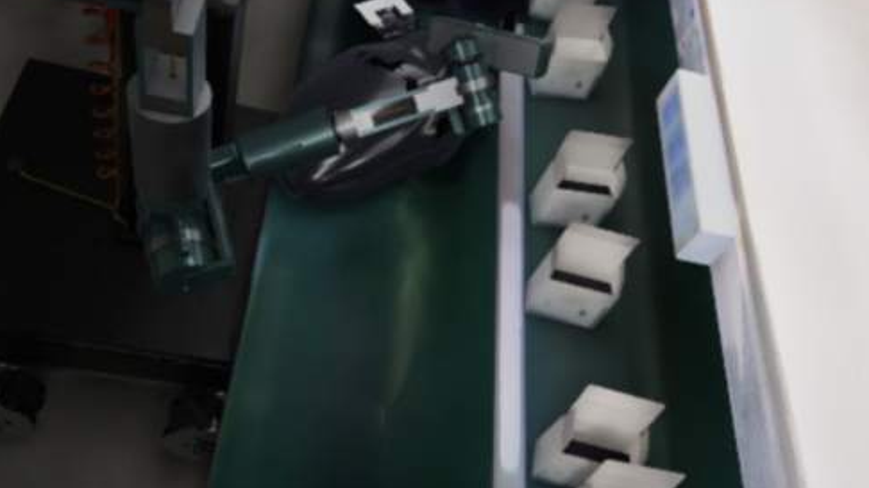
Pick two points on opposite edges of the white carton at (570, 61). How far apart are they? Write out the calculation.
Actual size ≈ 16.4 cm
Opposite edges: (556, 96), (595, 5)
Size in pixels = sqrt((595 - 556)^2 + (96 - 5)^2) = 99 px
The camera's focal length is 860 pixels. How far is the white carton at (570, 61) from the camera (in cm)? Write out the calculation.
Distance = focal length * actual size / size in pixels = 860 * 16.4 / 99 = 142.5 cm
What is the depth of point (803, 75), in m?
0.867
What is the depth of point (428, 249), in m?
1.206
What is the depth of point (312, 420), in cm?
101.7
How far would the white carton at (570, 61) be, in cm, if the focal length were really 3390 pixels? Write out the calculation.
Distance = focal length * actual size / size in pixels = 3390 * 16.4 / 99 = 561.6 cm
